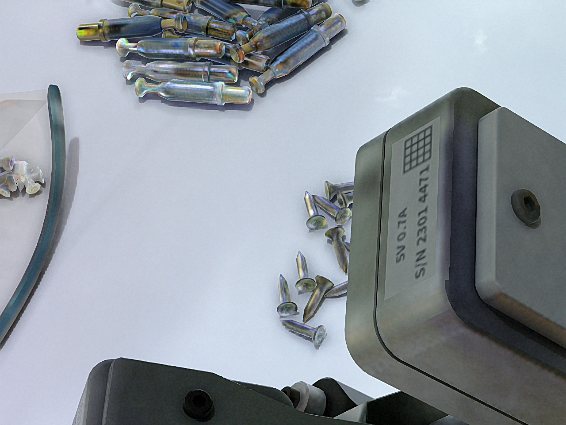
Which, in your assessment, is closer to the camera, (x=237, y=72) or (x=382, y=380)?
(x=382, y=380)

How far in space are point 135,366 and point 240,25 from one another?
28.9cm

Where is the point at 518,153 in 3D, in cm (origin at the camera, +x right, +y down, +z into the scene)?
(3.5, -0.9, 27.1)

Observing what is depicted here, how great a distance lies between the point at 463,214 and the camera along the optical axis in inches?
10.39

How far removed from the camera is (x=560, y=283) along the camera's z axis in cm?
26.6

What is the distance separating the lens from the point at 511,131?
0.272 metres

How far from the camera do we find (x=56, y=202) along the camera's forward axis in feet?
1.942

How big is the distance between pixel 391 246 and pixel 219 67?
0.353 metres

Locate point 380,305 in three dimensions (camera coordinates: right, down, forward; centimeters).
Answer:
(1.4, 1.3, 26.6)

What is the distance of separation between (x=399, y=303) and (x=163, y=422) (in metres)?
0.098

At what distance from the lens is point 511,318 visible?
0.859 feet

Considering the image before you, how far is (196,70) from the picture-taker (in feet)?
2.024

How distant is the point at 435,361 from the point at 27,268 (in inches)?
13.20

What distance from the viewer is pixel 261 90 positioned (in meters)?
0.614

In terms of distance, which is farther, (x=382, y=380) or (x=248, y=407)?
(x=248, y=407)

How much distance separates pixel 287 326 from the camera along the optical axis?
56.2cm

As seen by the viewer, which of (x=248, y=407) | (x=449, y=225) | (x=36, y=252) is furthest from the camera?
(x=36, y=252)
